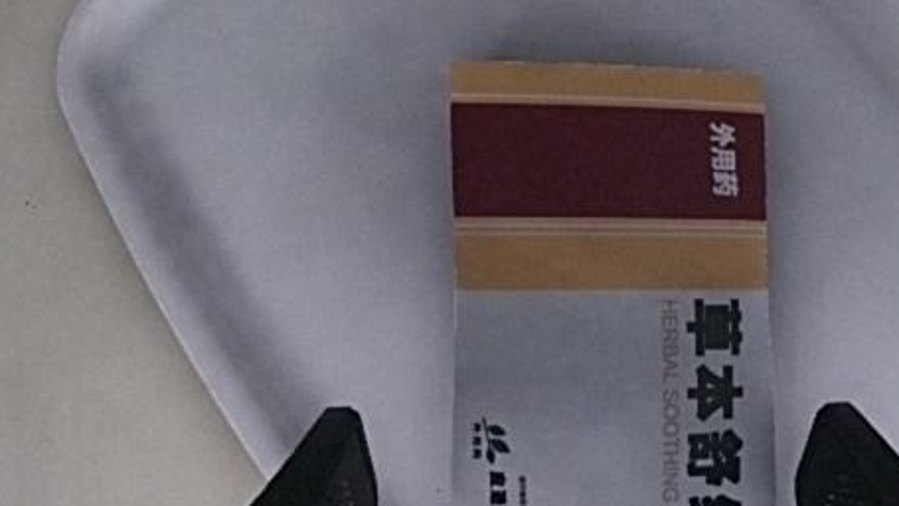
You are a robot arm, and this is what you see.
Along the gripper's axis, how far is pixel [696, 113] ahead of the jaws? Use cm. Digits only.
4.2

Which way is pixel [696, 113] from the fingertips, left or right, and how far? Use cm.
right by 2.0

